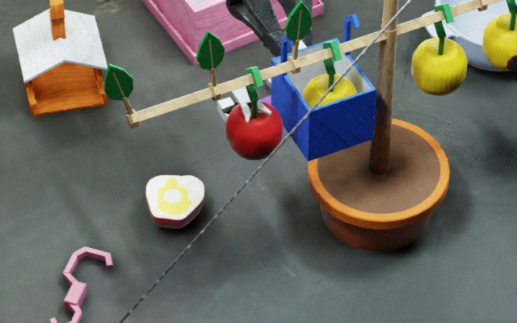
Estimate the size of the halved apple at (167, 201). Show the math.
Actual size ≈ 5.0 cm
Endpoints: (147, 201), (203, 201)
Size in the image = 203 − 147 = 56 px
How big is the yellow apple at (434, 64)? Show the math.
Actual size ≈ 4.8 cm
Endpoints: (414, 80), (460, 45)
Size in the image = √((460 − 414)² + (80 − 45)²) = 58 px
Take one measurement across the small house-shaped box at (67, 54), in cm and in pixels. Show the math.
Actual size ≈ 7.8 cm
Endpoints: (20, 64), (102, 47)
Size in the image = √((102 − 20)² + (64 − 47)²) = 84 px
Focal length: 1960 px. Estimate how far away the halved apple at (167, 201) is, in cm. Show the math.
Depth = focal length × actual size ÷ size in the image = 1960 × 5.0 ÷ 56 = 175.0 cm
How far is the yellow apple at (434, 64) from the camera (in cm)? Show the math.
Depth = focal length × actual size ÷ size in the image = 1960 × 4.8 ÷ 58 = 162.2 cm
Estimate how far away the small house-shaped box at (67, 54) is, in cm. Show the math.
Depth = focal length × actual size ÷ size in the image = 1960 × 7.8 ÷ 84 = 182.0 cm
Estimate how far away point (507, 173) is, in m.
1.791
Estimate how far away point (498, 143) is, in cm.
181.6
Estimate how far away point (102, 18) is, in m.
1.926
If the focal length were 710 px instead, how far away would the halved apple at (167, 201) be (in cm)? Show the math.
Depth = focal length × actual size ÷ size in the image = 710 × 5.0 ÷ 56 = 63.4 cm
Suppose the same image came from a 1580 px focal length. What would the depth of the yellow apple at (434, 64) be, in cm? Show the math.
Depth = focal length × actual size ÷ size in the image = 1580 × 4.8 ÷ 58 = 130.8 cm
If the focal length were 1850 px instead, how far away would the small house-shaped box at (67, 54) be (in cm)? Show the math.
Depth = focal length × actual size ÷ size in the image = 1850 × 7.8 ÷ 84 = 171.8 cm
